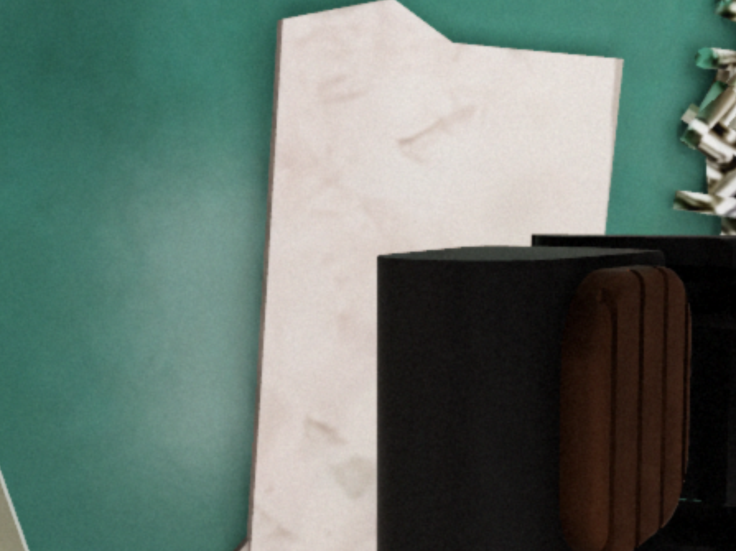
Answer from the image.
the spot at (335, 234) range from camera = 184 mm
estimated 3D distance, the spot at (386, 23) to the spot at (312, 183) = 37 mm
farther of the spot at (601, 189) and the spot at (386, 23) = The spot at (601, 189)
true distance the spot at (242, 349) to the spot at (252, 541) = 44 mm
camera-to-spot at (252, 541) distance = 193 mm
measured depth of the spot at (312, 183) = 180 mm
